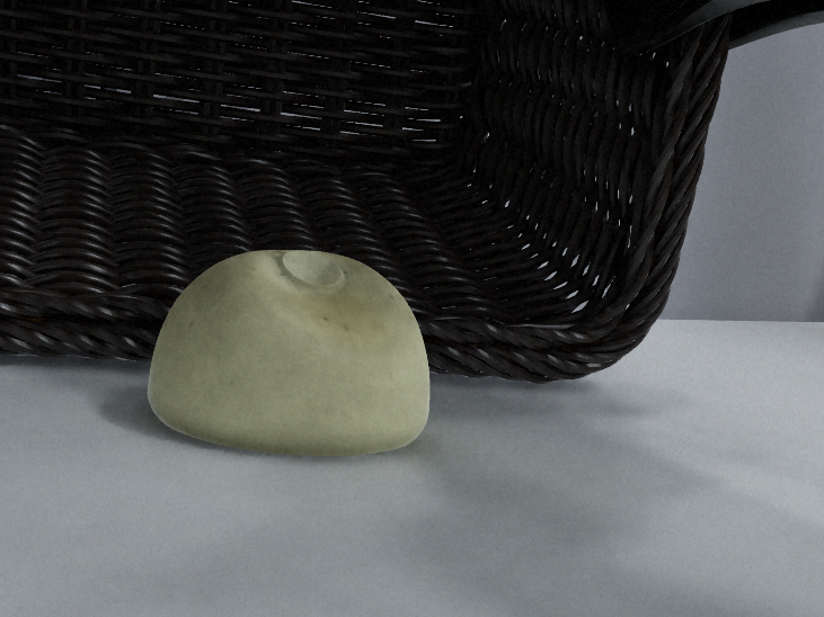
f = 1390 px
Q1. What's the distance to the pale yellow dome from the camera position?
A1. ~30.1 centimeters

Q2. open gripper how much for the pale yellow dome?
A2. ~6.0 centimeters

